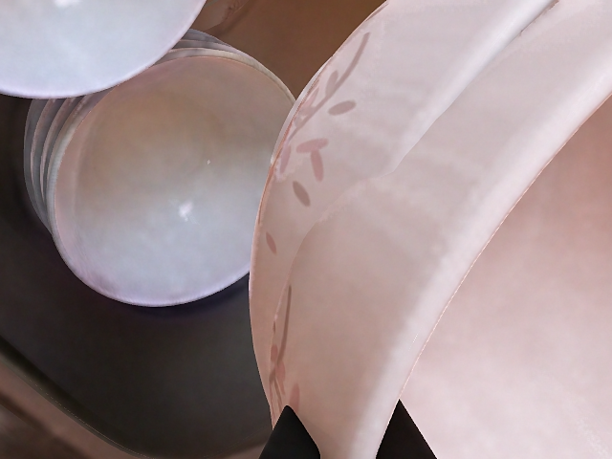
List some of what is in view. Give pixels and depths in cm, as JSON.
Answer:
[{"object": "floral bowl", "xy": [347, 141], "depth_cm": 8.9}]

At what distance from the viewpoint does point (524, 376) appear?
0.515ft

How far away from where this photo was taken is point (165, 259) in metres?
0.367

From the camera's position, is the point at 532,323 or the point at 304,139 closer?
the point at 304,139

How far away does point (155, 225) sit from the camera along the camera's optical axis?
37.5 cm

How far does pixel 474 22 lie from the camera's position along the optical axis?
0.269 ft

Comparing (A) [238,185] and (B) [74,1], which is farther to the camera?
(A) [238,185]

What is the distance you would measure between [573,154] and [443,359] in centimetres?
4.7

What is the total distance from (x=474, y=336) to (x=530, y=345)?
0.013m

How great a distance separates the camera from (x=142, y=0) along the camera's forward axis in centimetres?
29.4

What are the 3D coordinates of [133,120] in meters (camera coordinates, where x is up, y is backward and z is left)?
(0.050, -0.355, 0.080)

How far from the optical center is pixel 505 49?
3.07 inches

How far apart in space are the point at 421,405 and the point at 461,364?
13mm

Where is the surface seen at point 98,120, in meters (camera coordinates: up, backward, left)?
(0.049, -0.345, 0.092)

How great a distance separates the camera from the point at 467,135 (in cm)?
7.2

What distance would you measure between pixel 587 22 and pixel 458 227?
0.96 inches

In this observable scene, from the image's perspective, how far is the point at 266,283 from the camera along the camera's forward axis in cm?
10.2
